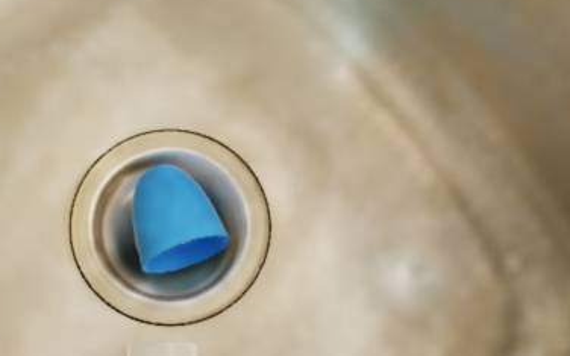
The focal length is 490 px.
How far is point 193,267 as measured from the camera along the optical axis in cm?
30.0

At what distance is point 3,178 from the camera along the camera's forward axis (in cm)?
25.7

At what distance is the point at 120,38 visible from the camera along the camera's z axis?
0.980 ft

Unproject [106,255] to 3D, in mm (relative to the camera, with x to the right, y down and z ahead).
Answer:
(-106, 46, 275)

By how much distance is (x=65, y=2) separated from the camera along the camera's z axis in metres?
0.30

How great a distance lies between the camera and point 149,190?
0.866ft

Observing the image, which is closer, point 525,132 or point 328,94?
point 525,132

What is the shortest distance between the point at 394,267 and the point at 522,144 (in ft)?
0.29

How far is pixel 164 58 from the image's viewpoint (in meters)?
0.30

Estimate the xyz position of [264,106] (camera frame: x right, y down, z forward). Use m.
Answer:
(-0.015, -0.043, 0.306)

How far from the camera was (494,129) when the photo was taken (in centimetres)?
29.9

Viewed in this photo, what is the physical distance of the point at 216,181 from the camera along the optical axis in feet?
1.00

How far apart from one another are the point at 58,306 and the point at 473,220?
23.8 cm

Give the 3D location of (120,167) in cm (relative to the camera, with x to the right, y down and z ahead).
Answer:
(-9.8, -0.7, 27.9)

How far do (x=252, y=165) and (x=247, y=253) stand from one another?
0.05 metres

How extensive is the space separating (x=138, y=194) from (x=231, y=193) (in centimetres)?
5.9

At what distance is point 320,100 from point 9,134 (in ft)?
0.62

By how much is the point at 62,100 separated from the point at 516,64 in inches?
9.40

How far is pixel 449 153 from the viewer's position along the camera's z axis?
1.025 ft
